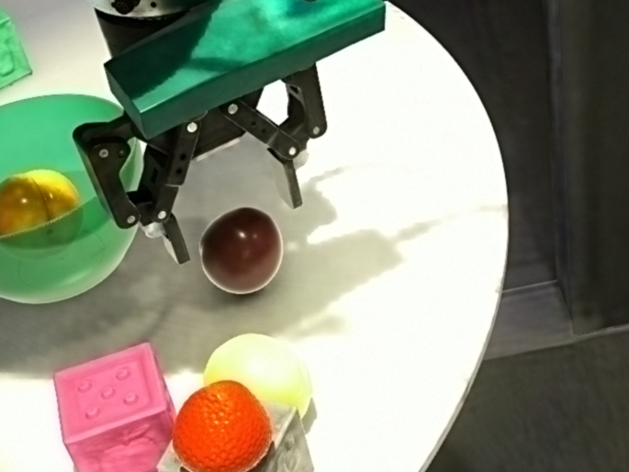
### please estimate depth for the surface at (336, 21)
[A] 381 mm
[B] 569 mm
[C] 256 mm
B

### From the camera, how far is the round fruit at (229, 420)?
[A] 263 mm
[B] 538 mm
B

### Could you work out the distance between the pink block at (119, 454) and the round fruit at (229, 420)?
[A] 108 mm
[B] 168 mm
A

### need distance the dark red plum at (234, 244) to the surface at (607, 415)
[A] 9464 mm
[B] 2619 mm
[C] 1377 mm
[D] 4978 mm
C

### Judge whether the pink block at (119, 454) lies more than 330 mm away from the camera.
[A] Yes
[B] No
A

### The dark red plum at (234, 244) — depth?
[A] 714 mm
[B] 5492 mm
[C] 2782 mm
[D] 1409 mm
A

